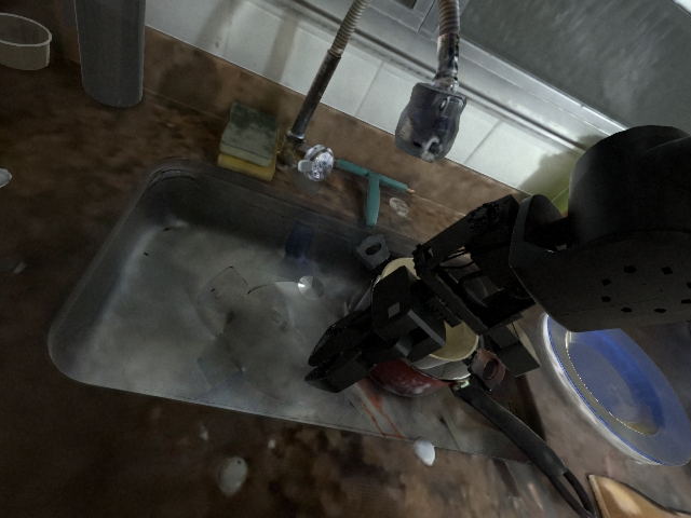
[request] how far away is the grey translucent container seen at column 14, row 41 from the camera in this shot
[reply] ~17.4 inches
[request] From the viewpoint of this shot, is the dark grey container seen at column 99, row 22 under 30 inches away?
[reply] yes
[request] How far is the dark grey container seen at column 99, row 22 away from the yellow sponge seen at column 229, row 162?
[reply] ~7.8 inches
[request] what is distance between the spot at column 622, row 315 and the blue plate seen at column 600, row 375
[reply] ~15.6 inches
